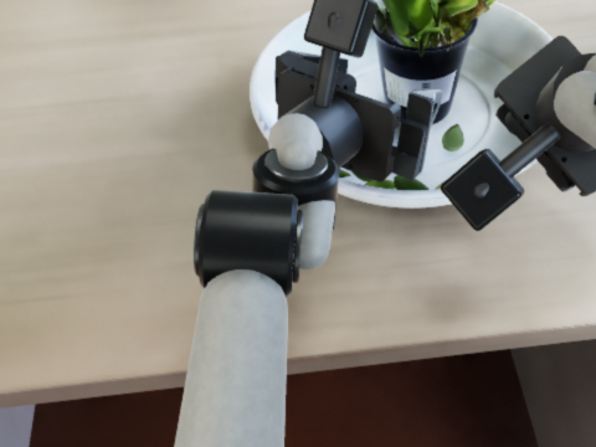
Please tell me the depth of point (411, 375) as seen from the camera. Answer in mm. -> Approx. 1394 mm.
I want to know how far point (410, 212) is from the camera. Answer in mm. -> Approx. 701 mm.
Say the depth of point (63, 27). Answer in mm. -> Approx. 922 mm.
